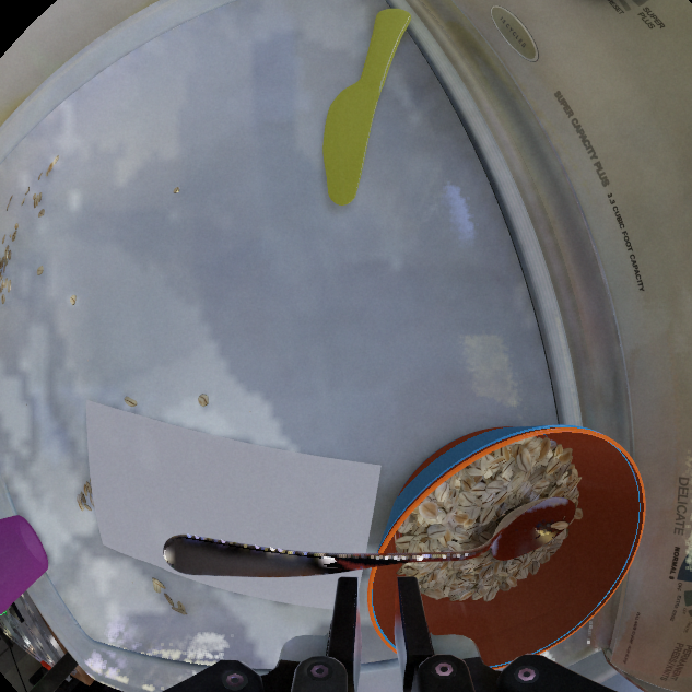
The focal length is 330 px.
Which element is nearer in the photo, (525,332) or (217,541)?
(217,541)

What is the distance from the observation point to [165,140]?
5.97 inches

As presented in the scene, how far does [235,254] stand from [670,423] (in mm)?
209

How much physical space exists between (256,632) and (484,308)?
0.230 meters

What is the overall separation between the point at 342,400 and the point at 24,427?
24.5 cm

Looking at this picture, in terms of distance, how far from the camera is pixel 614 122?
3.19 inches

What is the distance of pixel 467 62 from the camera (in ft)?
0.462

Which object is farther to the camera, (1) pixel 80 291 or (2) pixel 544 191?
(1) pixel 80 291

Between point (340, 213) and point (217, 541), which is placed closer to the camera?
point (217, 541)

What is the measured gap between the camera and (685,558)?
72 millimetres

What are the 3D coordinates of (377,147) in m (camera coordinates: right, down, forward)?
(0.014, -0.098, 0.144)

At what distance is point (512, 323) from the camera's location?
140 mm

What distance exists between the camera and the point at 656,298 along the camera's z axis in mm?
89

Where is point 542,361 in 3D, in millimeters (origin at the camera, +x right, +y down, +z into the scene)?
(94, 6, 139)

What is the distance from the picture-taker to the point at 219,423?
0.145m

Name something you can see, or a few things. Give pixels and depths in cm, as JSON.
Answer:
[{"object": "bowl", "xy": [444, 466], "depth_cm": 9.6}, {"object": "metal spoon", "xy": [206, 555], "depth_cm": 6.8}, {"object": "rolled oats", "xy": [483, 496], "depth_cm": 11.4}, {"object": "washer lid", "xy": [411, 337], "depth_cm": 14.1}, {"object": "yellow plastic knife", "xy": [337, 151], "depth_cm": 14.0}]

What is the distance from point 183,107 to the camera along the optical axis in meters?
0.152

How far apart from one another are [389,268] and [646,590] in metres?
0.227
